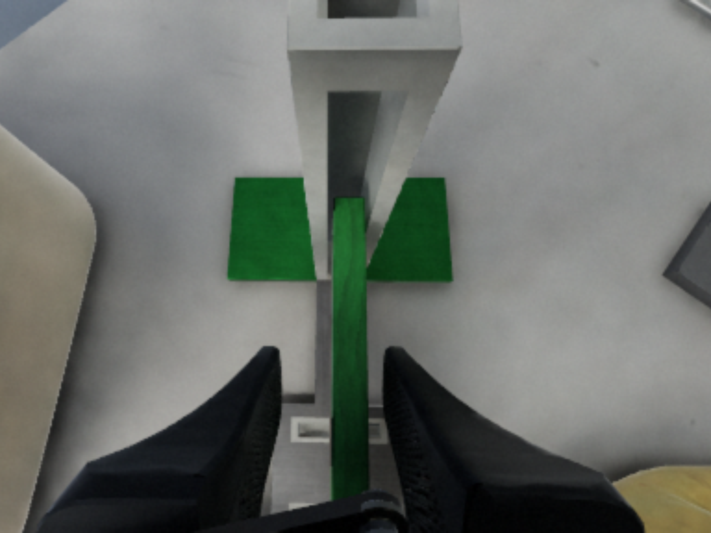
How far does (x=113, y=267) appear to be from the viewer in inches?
8.27

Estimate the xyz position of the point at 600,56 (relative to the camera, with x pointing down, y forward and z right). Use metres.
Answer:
(-0.145, 0.274, 0.167)

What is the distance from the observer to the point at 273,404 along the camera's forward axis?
10.5 centimetres

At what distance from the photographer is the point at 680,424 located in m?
0.216

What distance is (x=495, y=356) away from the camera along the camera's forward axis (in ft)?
0.710

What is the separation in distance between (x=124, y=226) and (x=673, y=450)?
333mm

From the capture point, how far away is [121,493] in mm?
47

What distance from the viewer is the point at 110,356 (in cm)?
19.7

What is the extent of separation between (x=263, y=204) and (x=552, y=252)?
17.7 centimetres

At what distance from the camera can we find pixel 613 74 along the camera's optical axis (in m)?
0.271

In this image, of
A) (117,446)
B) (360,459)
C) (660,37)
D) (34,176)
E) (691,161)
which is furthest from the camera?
(660,37)

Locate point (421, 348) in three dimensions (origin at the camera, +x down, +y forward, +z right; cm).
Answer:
(4.7, 21.4, 3.5)

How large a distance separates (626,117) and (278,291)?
0.836ft

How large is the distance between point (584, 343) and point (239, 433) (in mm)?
215

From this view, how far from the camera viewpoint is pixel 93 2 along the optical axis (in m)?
0.257

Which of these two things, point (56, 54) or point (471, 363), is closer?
point (471, 363)

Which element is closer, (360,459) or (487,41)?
(360,459)
